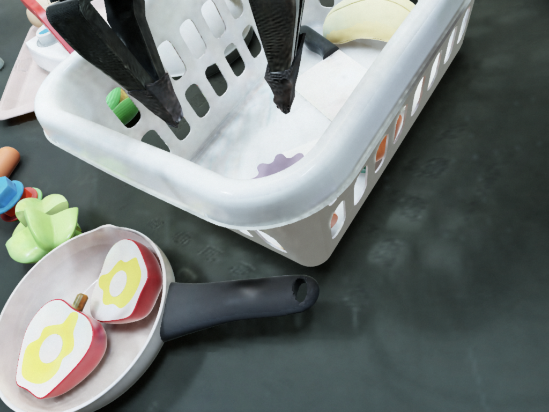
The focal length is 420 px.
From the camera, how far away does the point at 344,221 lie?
0.781 ft

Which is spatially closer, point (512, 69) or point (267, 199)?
point (267, 199)

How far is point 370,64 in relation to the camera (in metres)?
0.336

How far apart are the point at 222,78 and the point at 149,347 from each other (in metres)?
0.263

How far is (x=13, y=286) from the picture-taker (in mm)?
318

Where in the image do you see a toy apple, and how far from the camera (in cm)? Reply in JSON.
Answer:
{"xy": [135, 271], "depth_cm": 25.1}

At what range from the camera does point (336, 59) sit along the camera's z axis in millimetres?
341

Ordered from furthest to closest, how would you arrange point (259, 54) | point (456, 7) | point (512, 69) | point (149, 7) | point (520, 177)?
point (259, 54)
point (512, 69)
point (149, 7)
point (520, 177)
point (456, 7)

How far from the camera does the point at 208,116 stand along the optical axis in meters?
0.334

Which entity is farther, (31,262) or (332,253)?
(31,262)

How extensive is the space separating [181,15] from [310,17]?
0.143 m

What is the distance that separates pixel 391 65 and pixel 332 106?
151mm

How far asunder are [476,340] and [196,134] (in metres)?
0.238

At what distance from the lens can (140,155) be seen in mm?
178

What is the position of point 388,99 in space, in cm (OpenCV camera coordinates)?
(4.6, -4.3, 16.7)

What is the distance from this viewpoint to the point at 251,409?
0.218 m

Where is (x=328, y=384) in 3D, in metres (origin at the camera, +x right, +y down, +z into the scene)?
(0.028, 0.092, 0.214)

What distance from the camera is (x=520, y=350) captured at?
0.199 m
